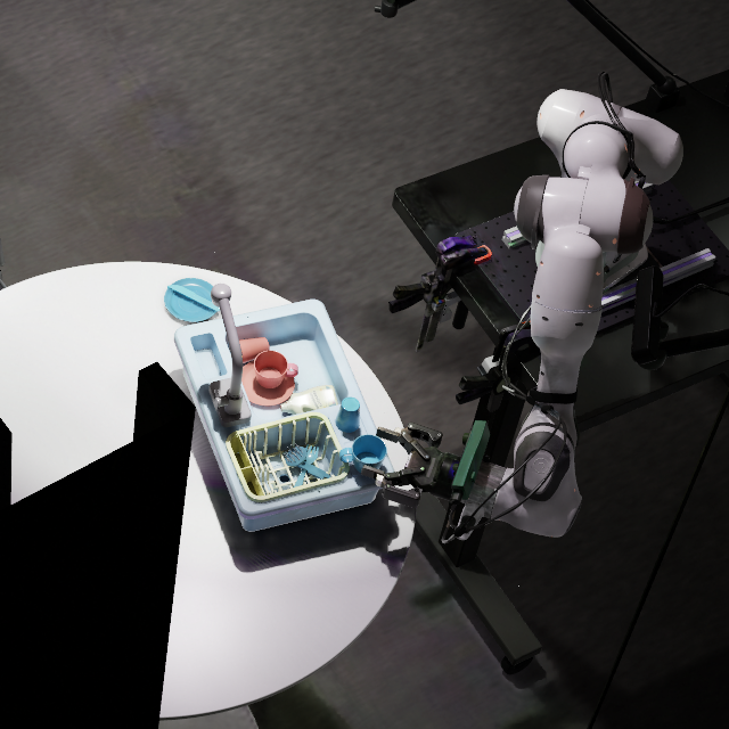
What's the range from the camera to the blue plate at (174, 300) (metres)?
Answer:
4.1 m
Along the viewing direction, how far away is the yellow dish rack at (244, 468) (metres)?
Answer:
3.8 m
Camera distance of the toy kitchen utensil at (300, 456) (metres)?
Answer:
3.9 m
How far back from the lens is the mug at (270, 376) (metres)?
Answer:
4.0 m
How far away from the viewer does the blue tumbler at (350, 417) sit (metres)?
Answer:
3.9 m
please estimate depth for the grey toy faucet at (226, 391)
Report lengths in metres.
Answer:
3.9 m
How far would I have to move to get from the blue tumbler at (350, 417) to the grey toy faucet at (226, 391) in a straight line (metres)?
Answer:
0.2 m
